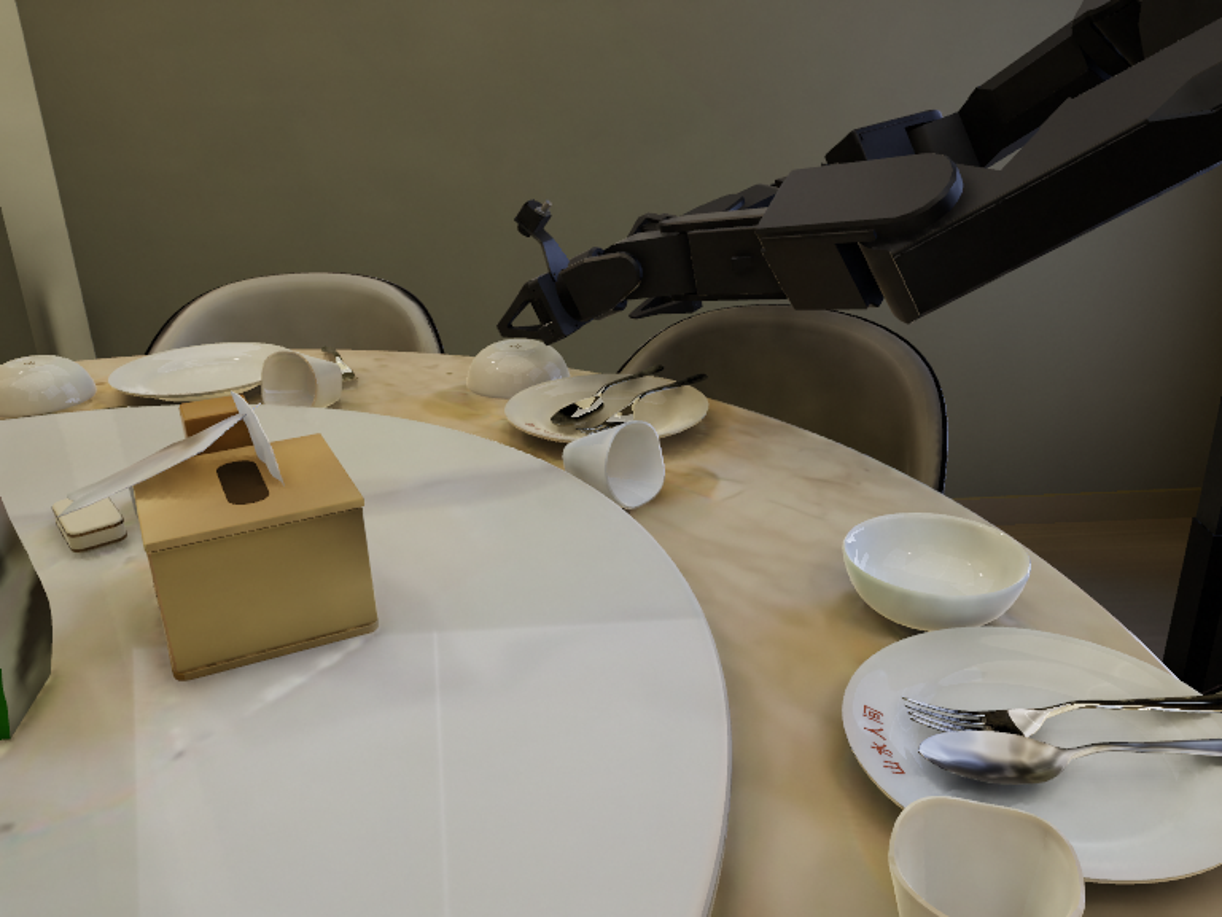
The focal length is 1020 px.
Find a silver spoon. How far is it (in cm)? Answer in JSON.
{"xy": [998, 749], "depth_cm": 53.3}
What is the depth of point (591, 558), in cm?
71.2
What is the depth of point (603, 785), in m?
0.50
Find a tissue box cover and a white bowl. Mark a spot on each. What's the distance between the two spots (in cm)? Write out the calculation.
Tissue box cover: pixel (233, 487), depth ~ 61.6 cm
White bowl: pixel (961, 591), depth ~ 69.7 cm
Difference in the image plane ~ 47.3 cm
Depth difference = 69.7 - 61.6 = 8.1 cm
Distance = sqrt(difference in the image plane**2 + depth difference**2) = sqrt(47.3**2 + 8.1**2) = 48.0 cm
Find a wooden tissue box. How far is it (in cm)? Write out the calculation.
Location: (263, 612)
Edges: (162, 617), (372, 571)
Size in pixels = sqrt((372 - 162)**2 + (617 - 571)**2) = 215 px
True size ~ 11.8 cm
Depth = focal length * true size / size in pixels = 1020 * 11.8 / 215 = 56.0 cm
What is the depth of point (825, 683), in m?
0.61
